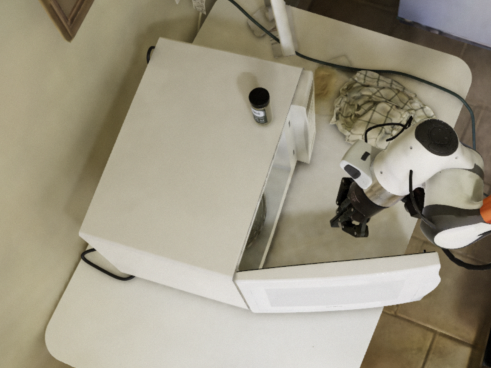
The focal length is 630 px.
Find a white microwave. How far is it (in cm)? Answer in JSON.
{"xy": [211, 174], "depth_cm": 139.0}
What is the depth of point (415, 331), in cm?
230.5
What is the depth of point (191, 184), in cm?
138.6
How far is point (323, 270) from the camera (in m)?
1.30
